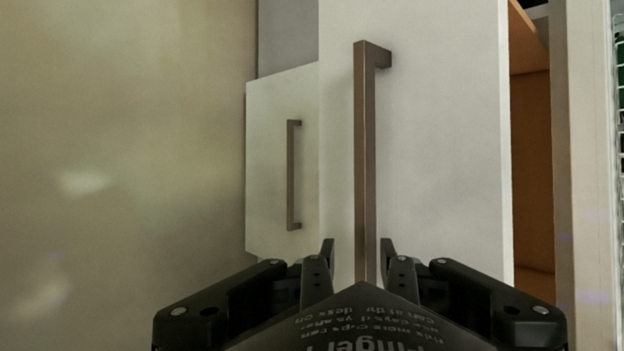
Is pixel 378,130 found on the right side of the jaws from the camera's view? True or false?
true
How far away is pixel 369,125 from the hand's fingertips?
About 3.3 inches.
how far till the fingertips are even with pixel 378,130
Estimated 1.4 inches.
